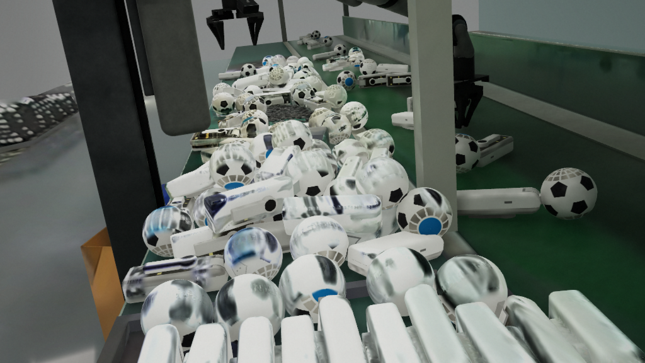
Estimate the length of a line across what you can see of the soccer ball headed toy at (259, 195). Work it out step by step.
Physical size ~ 17.5 cm
Edge pixels: (206, 219), (331, 165)
Apparent size = sqrt((331 - 206)**2 + (219 - 165)**2) = 136 px
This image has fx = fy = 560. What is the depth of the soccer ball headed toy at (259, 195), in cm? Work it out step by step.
Distance from the camera = focal length * physical size / apparent size = 560 * 17.5 / 136 = 72.1 cm
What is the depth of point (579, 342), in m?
0.41
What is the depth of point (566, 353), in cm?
38.2
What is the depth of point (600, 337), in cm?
38.5
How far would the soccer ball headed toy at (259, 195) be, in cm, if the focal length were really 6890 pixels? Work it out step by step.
Distance from the camera = focal length * physical size / apparent size = 6890 * 17.5 / 136 = 886.6 cm
